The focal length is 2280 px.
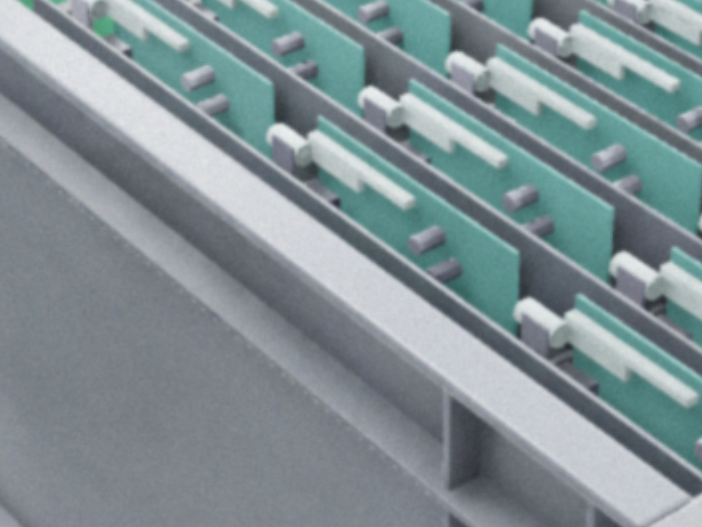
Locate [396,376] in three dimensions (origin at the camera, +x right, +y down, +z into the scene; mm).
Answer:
(12, 31, 619)

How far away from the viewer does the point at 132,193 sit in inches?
28.02

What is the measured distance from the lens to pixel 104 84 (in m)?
0.691

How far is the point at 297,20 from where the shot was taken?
0.802 metres

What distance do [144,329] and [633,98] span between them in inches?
7.40

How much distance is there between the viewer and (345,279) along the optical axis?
0.606m

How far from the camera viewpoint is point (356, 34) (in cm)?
79.8

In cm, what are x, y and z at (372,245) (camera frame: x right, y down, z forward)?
(0.7, -0.5, 69.0)

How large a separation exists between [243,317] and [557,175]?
0.115m

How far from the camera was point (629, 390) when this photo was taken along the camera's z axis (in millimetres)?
652

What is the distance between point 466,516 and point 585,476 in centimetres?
5.8

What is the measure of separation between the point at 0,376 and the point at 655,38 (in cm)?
27.7

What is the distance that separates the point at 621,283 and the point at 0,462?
31.4cm

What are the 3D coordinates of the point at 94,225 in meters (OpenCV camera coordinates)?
(-0.083, -0.012, 0.744)

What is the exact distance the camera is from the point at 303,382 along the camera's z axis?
0.635m

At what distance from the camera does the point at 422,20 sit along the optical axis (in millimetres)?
807

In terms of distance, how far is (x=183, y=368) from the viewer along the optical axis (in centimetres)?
72.8

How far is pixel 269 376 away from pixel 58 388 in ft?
0.530
